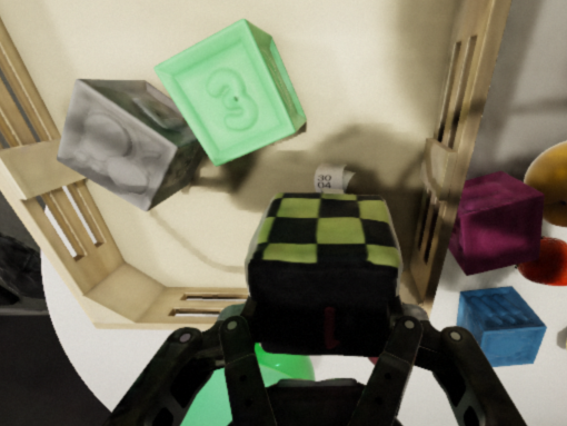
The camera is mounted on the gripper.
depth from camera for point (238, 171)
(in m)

That's 0.228 metres.

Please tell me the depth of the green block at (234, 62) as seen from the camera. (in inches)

It's roughly 6.0 inches from the lens.

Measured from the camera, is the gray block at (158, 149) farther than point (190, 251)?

no

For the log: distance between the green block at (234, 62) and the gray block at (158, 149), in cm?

6.8 centimetres

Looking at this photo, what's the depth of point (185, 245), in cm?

Roughly 27.2 centimetres.

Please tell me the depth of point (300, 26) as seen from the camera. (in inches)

Roughly 7.0 inches from the viewpoint.

